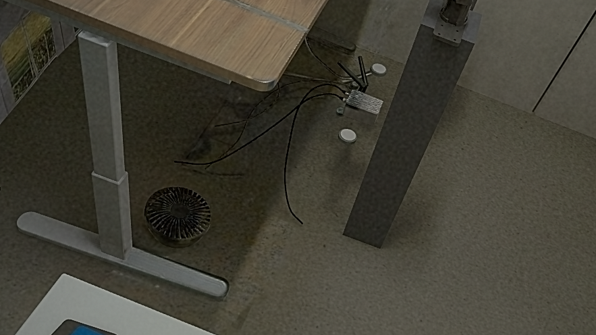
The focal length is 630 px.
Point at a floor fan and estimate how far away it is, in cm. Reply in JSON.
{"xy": [185, 226], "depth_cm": 197.4}
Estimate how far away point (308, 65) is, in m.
2.726
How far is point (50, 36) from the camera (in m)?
1.824
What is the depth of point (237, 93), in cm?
251.9
